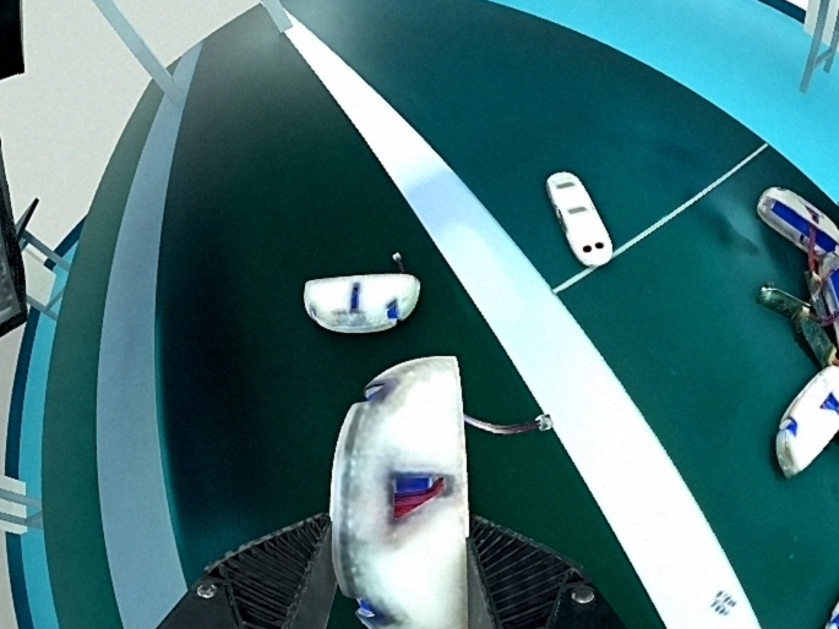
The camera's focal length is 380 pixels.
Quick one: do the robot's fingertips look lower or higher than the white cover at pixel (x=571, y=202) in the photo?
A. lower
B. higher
A
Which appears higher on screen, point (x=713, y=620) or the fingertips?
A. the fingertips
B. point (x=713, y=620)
A
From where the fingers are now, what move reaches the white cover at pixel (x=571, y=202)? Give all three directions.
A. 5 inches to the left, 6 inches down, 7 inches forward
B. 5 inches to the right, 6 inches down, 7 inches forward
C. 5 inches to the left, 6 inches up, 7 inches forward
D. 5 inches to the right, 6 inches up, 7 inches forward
D
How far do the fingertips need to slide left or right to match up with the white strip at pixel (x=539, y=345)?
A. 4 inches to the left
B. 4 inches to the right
B
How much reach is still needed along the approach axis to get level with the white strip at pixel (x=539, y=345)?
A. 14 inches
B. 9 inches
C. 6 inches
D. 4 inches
C
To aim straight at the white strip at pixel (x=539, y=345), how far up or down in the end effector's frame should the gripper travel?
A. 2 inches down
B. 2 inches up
B
